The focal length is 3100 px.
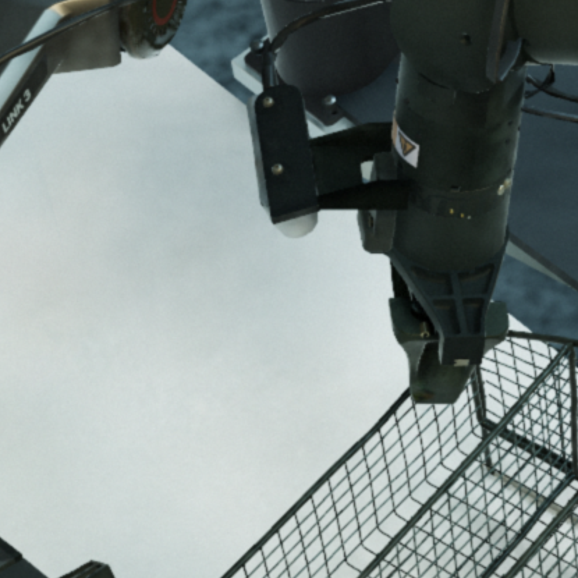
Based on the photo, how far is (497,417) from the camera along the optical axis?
5.311 ft

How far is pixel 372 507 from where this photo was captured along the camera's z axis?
5.435ft

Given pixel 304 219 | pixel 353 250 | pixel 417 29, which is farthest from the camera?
pixel 353 250

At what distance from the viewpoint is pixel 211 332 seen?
174.9 cm

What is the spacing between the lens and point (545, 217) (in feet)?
5.70

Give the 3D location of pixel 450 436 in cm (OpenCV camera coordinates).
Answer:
(8.4, 7.7, 160.7)

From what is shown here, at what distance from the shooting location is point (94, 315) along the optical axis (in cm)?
176.8

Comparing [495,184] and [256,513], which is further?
[256,513]

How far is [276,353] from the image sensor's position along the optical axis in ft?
5.68

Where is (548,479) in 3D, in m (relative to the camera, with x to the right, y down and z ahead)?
(0.138, 0.102, 1.652)

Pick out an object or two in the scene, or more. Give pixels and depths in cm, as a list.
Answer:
- black wire rack (560,517): 139.7 cm

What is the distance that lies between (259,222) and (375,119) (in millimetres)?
90

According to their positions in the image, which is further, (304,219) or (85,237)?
(85,237)

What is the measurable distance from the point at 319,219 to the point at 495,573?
301 millimetres

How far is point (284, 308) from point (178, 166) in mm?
131

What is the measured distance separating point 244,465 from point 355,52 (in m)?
0.27

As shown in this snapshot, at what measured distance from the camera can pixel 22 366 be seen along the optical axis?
175.1cm

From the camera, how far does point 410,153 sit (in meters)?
1.41
